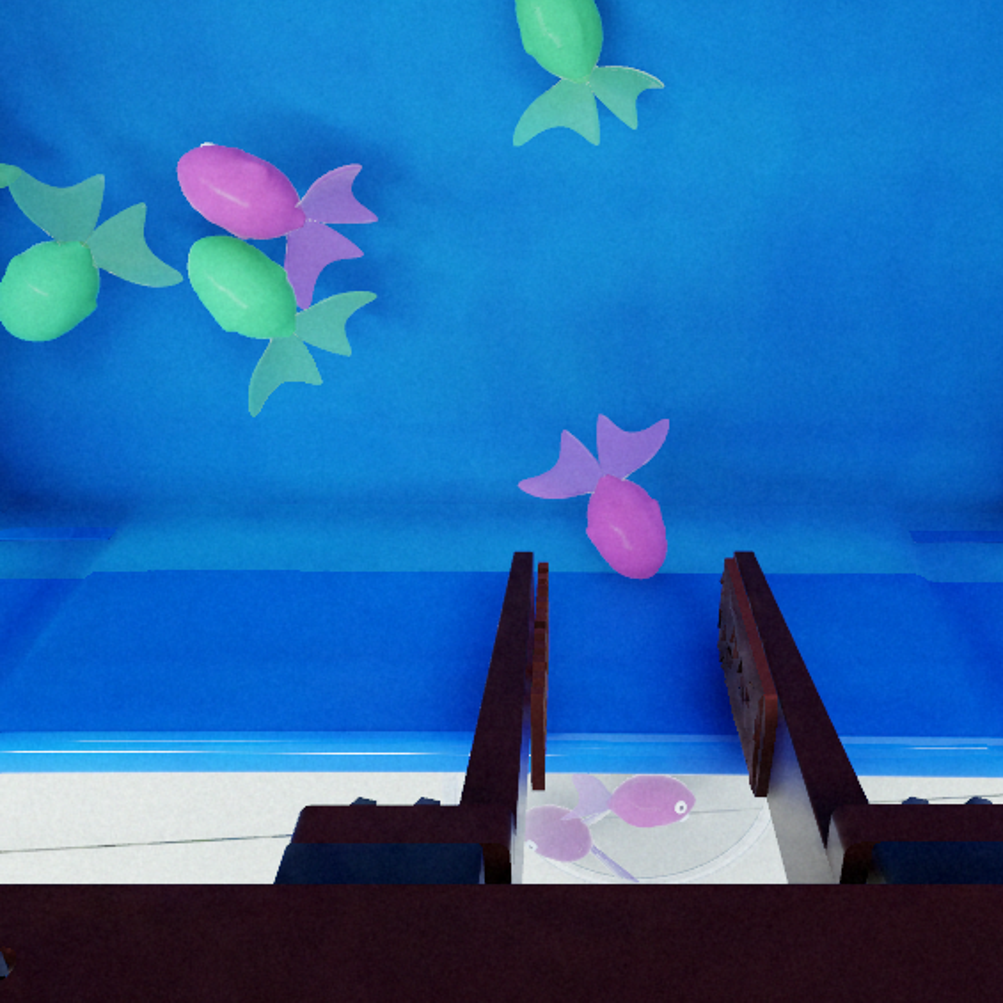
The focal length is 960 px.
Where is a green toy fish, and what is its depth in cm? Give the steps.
Position in the image: (59, 292)
Endpoints: (89, 314), (96, 174)
Span in pixels = sqrt((96 - 89)^2 + (314 - 174)^2) = 140 px
True span: about 3.0 cm
Distance from the camera = focal length * true span / span in pixels = 960 * 3.0 / 140 = 20.6 cm
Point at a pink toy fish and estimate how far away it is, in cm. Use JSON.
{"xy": [631, 526], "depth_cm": 22.0}
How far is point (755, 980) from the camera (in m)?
0.094
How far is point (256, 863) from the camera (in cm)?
31.2
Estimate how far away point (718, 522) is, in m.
0.250
